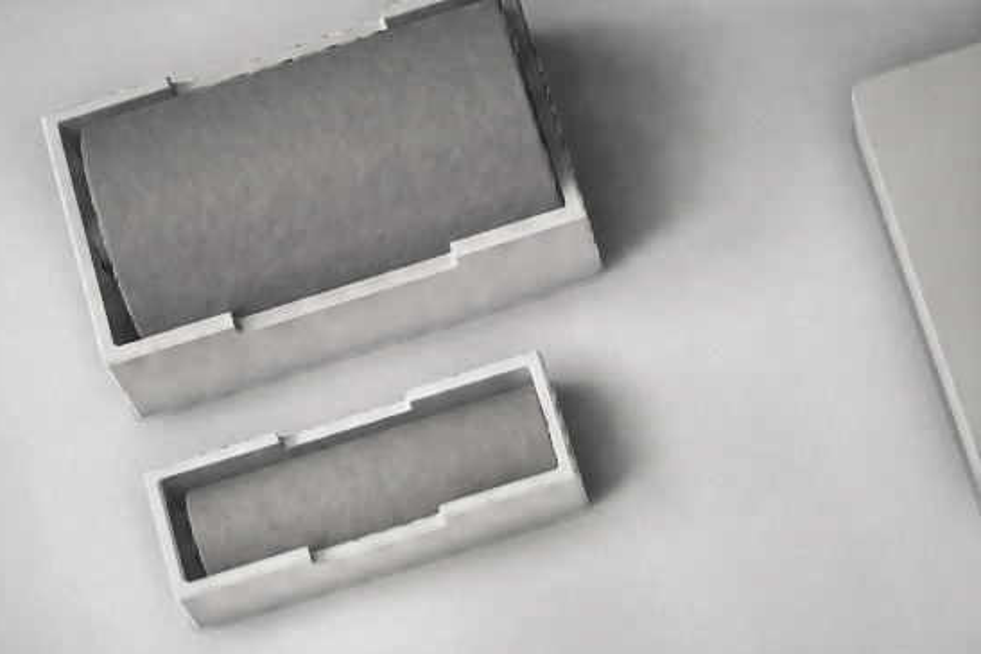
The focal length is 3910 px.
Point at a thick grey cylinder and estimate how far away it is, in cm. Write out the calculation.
Location: (388, 171)
Edge pixels: (93, 244), (534, 105)
Apparent size = sqrt((534 - 93)^2 + (244 - 105)^2) = 462 px
Real size ≈ 6.0 cm
Distance = focal length * real size / apparent size = 3910 * 6.0 / 462 = 50.8 cm
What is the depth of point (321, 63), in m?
0.516
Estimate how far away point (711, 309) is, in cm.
52.7
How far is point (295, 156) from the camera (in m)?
0.509
